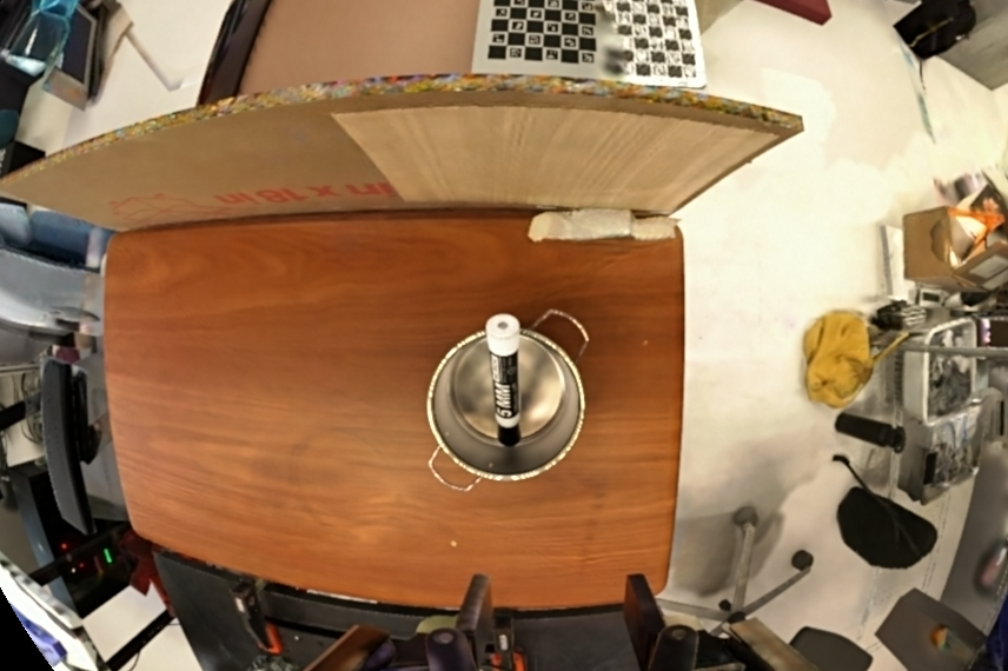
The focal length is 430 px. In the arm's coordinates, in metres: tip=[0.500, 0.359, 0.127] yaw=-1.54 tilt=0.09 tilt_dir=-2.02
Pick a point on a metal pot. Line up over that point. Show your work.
Metal pot: pixel (461, 426)
Where the gripper would land: (534, 452)
Gap right in the picture ≈ -0.054 m
Gap up in the picture ≈ 0.025 m
Picture right, in the arm's axes = (cos(yaw), sin(yaw)) = (cos(-1.54), sin(-1.54)) = (0.031, -1.000)
Picture up, in the arm's axes = (-sin(yaw), cos(yaw)) = (1.000, 0.031)
Move = gap right * picture right + gap up * picture up = -0.054 * (0.031, -1.000) + 0.025 * (1.000, 0.031) = (0.023, 0.055) m
Goal = tip + move = (0.500, 0.359) + (0.023, 0.055) = (0.523, 0.414) m
Length of the move = sqrt(0.023^2 + 0.055^2) = 0.060 m
Lined up to begin with (within 0.02 m)? 0.060 >= 0.02, so no
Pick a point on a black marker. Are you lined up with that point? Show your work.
Black marker: pixel (503, 389)
Where the gripper would land: (534, 452)
Gap right in the picture ≈ -0.021 m
Gap up in the picture ≈ 0.063 m
Picture right, in the arm's axes = (cos(yaw), sin(yaw)) = (cos(-1.54), sin(-1.54)) = (0.031, -1.000)
Picture up, in the arm's axes = (-sin(yaw), cos(yaw)) = (1.000, 0.031)
Move = gap right * picture right + gap up * picture up = -0.021 * (0.031, -1.000) + 0.063 * (1.000, 0.031) = (0.062, 0.023) m
Goal = tip + move = (0.500, 0.359) + (0.062, 0.023) = (0.562, 0.382) m
Length of the move = sqrt(0.062^2 + 0.023^2) = 0.066 m
Lined up (within 0.02 m)? 0.066 >= 0.02, so no
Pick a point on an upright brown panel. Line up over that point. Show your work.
Upright brown panel: pixel (250, 158)
Where the gripper would land: (534, 452)
Gap right in the picture ≈ -0.179 m
Gap up in the picture ≈ 0.202 m
Picture right, in the arm's axes = (cos(yaw), sin(yaw)) = (cos(-1.54), sin(-1.54)) = (0.031, -1.000)
Picture up, in the arm's axes = (-sin(yaw), cos(yaw)) = (1.000, 0.031)
Move = gap right * picture right + gap up * picture up = -0.179 * (0.031, -1.000) + 0.202 * (1.000, 0.031) = (0.196, 0.185) m
Goal = tip + move = (0.500, 0.359) + (0.196, 0.185) = (0.696, 0.544) m
Length of the move = sqrt(0.196^2 + 0.185^2) = 0.270 m
Lined up to begin with (within 0.02 m)? 0.270 >= 0.02, so no
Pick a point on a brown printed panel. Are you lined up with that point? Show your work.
Brown printed panel: pixel (439, 141)
Where the gripper would land: (534, 452)
Gap right in the picture ≈ -0.055 m
Gap up in the picture ≈ 0.200 m
Picture right, in the arm's axes = (cos(yaw), sin(yaw)) = (cos(-1.54), sin(-1.54)) = (0.031, -1.000)
Picture up, in the arm's axes = (-sin(yaw), cos(yaw)) = (1.000, 0.031)
Move = gap right * picture right + gap up * picture up = -0.055 * (0.031, -1.000) + 0.200 * (1.000, 0.031) = (0.198, 0.061) m
Goal = tip + move = (0.500, 0.359) + (0.198, 0.061) = (0.698, 0.420) m
Length of the move = sqrt(0.198^2 + 0.061^2) = 0.207 m
Lined up (within 0.02 m)? 0.207 >= 0.02, so no
